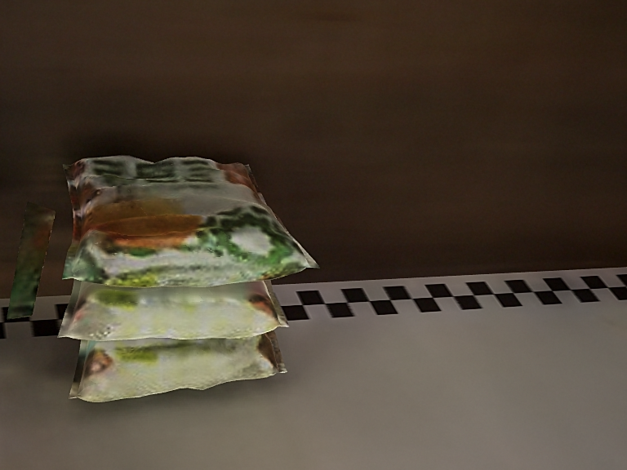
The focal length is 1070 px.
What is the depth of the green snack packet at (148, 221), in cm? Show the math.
True size ≈ 9.7 cm
Edge pixels: (73, 221), (282, 222)
Size in the image = √((282 - 73)² + (222 - 221)²) = 209 px
Distance = focal length · true size / size in the image = 1070 · 9.7 / 209 = 49.7 cm
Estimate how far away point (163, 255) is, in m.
0.472
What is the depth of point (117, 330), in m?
0.482
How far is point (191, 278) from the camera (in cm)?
48.0
